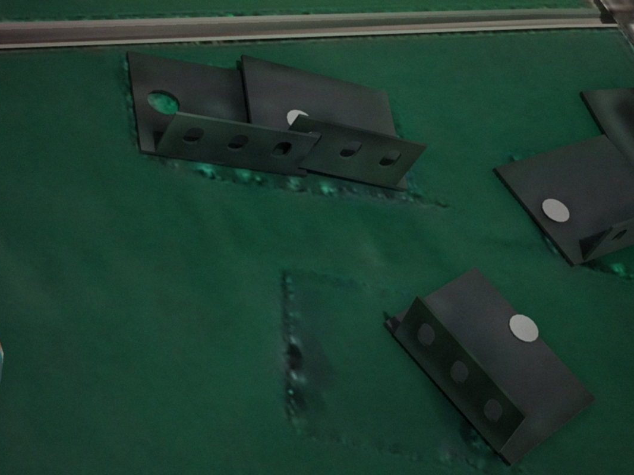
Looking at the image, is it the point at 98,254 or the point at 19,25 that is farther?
the point at 19,25

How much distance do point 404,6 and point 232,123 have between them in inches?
6.07

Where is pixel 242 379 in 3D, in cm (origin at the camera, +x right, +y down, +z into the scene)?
(-2.3, 4.4, 50.9)

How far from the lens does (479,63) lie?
0.663m

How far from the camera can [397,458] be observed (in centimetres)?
51.5

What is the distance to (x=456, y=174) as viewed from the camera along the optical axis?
61.3 cm

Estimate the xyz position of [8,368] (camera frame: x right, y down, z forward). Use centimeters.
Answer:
(-9.0, 3.8, 47.6)

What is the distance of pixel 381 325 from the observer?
0.549 m

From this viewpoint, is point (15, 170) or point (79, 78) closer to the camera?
point (15, 170)

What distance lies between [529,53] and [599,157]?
0.060 metres

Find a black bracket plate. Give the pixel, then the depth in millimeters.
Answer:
[512,382], 554 millimeters

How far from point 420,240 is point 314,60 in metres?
0.087

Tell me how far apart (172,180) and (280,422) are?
0.096m

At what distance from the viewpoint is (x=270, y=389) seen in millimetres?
511

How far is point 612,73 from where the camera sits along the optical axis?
69.8 cm

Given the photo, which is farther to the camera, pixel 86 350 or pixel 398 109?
pixel 398 109

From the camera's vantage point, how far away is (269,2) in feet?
2.090

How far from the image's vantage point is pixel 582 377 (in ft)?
1.881
